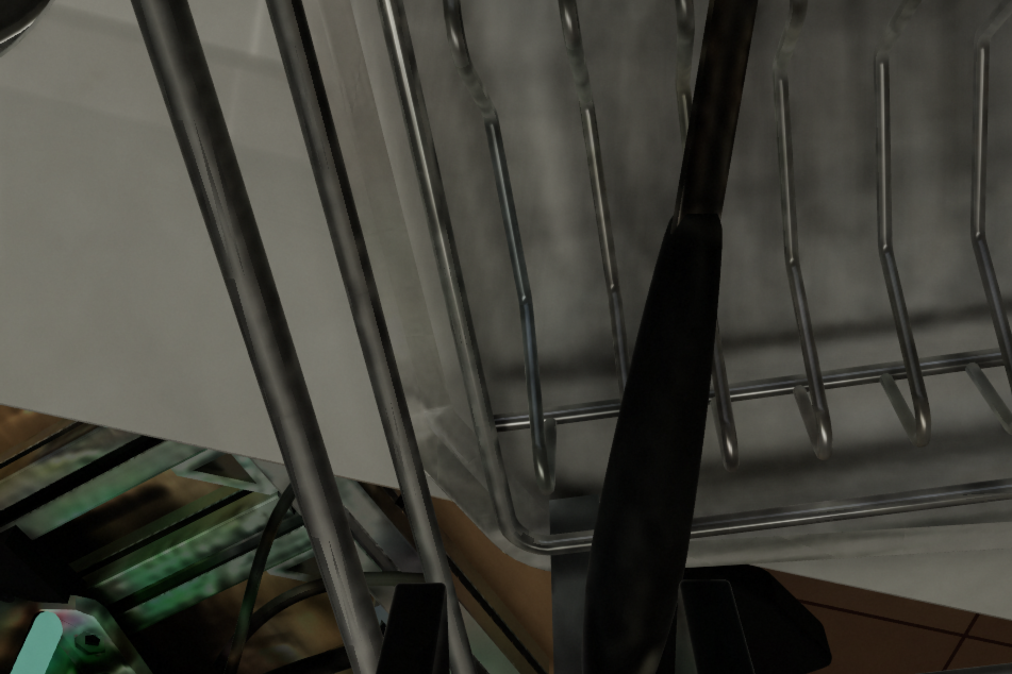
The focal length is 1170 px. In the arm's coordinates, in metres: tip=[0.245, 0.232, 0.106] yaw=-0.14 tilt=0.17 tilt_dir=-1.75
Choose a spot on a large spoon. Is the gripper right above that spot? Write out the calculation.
Large spoon: pixel (636, 491)
Spot straight below the gripper: (558, 179)
Gap right in the picture ≈ 0.017 m
Gap up in the picture ≈ -0.044 m
Picture right, in the arm's axes = (cos(yaw), sin(yaw)) = (cos(-0.14), sin(-0.14)) = (0.990, -0.140)
Picture up, in the arm's axes = (-sin(yaw), cos(yaw)) = (0.140, 0.990)
Move = gap right · picture right + gap up · picture up = 0.017 · (0.990, -0.140) + (-0.044) · (0.140, 0.990) = (0.011, -0.046) m
Target = tip + move = (0.245, 0.232) + (0.011, -0.046) = (0.256, 0.186) m
Length of the move = √(0.011² + (-0.046)²) = 0.047 m
Lined up (within 0.02 m)? 0.047 ≥ 0.02, so no
